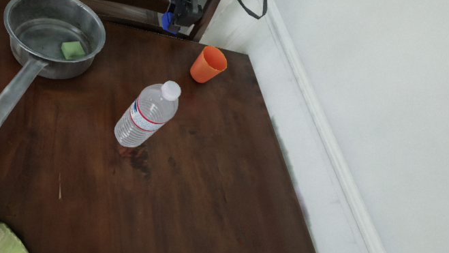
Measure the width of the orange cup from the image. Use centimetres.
Roughly 6.5 cm.
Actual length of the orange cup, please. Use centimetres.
Roughly 10.4 cm.
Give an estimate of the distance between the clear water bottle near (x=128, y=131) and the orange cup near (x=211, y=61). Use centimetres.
Roughly 33.6 cm.
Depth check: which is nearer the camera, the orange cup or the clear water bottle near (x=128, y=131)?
The clear water bottle.
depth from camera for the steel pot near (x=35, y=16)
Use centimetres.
Roughly 47.8 cm.
